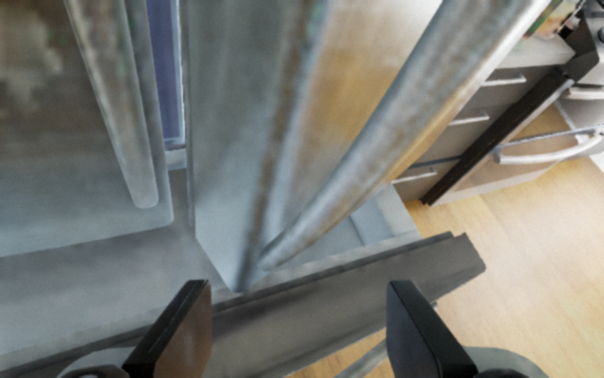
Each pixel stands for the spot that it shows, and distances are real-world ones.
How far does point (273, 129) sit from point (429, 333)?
0.151 meters

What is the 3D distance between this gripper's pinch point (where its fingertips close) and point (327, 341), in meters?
0.408

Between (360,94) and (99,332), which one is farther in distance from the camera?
(99,332)

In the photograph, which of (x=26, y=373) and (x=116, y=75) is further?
(x=26, y=373)

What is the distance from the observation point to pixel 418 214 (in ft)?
5.653

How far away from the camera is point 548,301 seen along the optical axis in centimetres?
163.5

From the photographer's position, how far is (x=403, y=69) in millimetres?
141

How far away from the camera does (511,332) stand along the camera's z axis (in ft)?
4.949

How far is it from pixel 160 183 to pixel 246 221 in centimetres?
15.3

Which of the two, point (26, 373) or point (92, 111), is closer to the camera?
point (92, 111)

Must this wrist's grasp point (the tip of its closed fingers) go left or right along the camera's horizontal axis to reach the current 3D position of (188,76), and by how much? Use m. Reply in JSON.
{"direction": "left", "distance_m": 0.084}

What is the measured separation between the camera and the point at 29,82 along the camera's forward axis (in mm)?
245

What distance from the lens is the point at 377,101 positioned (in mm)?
254

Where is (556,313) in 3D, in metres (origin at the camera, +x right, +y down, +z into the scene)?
(1.150, 0.561, 1.612)

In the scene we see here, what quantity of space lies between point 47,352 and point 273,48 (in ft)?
1.549

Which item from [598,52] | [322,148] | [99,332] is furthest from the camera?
[598,52]

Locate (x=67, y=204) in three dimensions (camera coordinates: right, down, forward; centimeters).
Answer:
(-24.3, 1.6, 37.0)

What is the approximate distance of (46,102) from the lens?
0.860ft

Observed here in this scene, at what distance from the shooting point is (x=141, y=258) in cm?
62.0

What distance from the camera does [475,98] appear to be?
3.526ft

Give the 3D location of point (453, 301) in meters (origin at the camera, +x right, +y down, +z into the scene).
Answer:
(0.645, 0.480, 1.519)

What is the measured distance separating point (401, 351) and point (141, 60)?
26.2 centimetres

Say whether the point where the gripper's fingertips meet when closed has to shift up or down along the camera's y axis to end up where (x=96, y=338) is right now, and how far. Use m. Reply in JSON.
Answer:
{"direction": "down", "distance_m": 0.154}

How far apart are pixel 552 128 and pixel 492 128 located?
0.275m

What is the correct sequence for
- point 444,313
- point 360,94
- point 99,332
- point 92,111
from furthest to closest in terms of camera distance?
point 444,313, point 99,332, point 92,111, point 360,94

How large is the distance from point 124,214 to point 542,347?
5.757 feet

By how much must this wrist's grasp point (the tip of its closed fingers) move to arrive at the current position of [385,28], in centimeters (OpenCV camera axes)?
(4.3, -11.6, 8.3)
